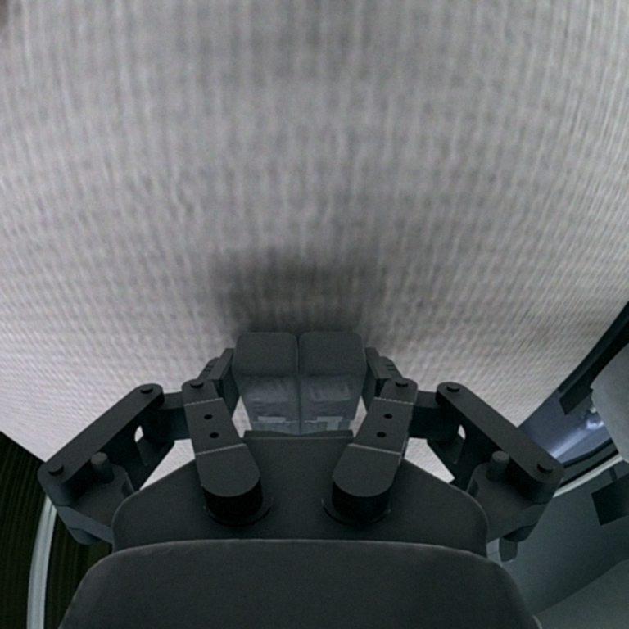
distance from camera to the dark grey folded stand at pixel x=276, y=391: 14.0 centimetres
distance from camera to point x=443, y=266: 13.2 centimetres
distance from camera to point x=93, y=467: 6.2 centimetres
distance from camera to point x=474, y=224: 11.6 centimetres
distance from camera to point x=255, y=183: 10.2 centimetres
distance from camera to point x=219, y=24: 6.2 centimetres
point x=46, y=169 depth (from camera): 8.3 centimetres
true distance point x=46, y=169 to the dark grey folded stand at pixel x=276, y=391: 13.8 centimetres
